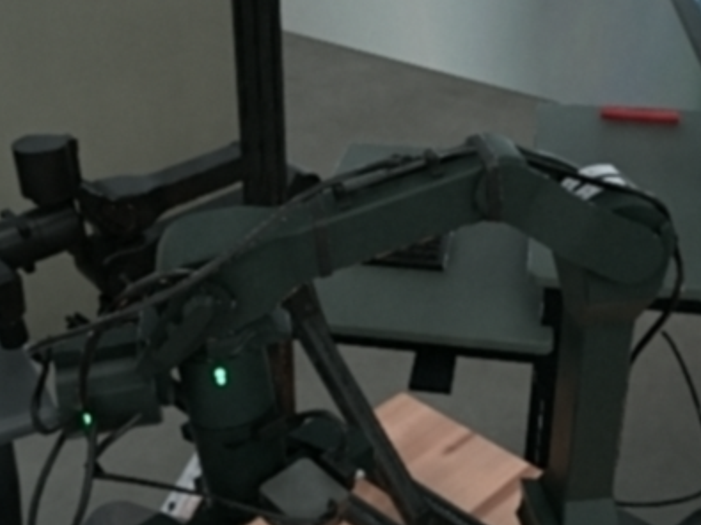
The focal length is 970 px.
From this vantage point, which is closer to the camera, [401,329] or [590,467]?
[590,467]

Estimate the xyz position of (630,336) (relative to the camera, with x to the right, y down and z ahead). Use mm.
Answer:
(179, 47, 623)

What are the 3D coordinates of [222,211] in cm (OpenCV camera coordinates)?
(-7.8, -3.1, 58.9)

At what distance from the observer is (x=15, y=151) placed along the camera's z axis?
0.99 m

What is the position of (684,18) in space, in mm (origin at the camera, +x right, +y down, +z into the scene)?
(422, -309, 1224)

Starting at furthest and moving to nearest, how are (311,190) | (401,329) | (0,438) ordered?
(401,329)
(0,438)
(311,190)

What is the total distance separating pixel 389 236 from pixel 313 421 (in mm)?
198

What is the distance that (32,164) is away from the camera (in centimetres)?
98.8

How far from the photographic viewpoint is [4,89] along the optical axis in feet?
7.54

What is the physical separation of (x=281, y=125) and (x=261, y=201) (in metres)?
0.07

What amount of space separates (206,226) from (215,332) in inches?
2.56

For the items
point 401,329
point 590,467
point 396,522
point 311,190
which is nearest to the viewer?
point 311,190

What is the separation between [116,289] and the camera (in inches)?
42.70

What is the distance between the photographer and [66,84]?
2.41 m

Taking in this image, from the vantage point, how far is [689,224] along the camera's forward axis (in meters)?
1.18

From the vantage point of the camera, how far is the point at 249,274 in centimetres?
55.1

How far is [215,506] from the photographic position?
0.63 meters

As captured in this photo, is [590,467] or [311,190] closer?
[311,190]

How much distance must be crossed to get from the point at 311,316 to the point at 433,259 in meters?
0.43

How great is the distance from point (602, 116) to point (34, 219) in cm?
89.4

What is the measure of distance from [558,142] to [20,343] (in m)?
0.80

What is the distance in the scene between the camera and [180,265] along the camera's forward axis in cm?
54.3
